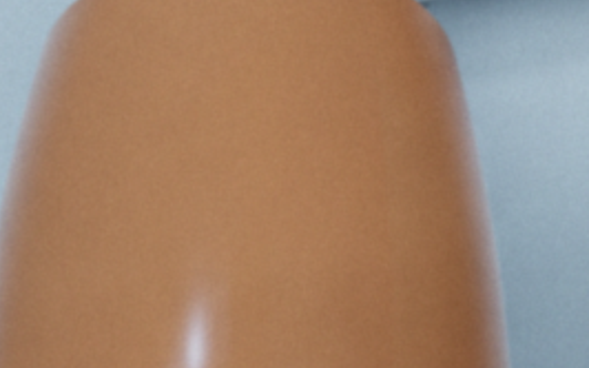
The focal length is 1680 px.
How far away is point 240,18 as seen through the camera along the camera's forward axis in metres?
0.11

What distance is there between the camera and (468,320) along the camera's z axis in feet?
0.35

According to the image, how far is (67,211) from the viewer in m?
0.11

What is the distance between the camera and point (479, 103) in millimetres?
190

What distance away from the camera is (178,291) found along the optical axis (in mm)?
100

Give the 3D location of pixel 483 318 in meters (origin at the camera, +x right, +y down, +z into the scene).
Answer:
(0.012, 0.009, 0.109)

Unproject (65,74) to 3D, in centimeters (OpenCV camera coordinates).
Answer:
(-1.6, -0.8, 11.6)

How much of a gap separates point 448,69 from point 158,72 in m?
0.02

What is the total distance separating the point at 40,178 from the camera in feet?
0.36

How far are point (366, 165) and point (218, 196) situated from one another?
1.0 cm

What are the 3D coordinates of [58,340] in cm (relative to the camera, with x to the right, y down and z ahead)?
(-1.4, 0.9, 10.2)

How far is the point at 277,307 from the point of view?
3.92 inches

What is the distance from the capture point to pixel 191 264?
0.10 metres

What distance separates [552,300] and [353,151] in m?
0.08

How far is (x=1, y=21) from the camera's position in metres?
0.20

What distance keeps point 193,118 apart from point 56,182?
10mm
